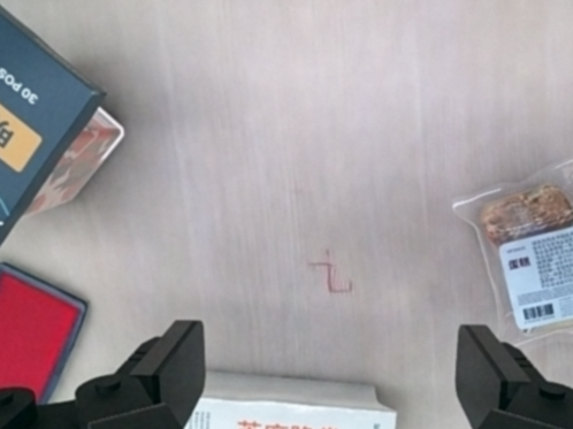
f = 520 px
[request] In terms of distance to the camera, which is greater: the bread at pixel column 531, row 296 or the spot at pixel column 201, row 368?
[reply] The bread at pixel column 531, row 296.
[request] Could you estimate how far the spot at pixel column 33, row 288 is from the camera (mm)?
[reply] ~449mm.
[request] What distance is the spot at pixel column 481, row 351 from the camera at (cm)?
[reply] ~12.1cm.
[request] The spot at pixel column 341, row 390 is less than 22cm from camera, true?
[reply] No.
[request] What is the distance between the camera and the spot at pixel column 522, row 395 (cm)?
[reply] ~9.8cm.
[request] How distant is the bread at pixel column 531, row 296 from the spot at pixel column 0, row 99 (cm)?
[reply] ~35.9cm.
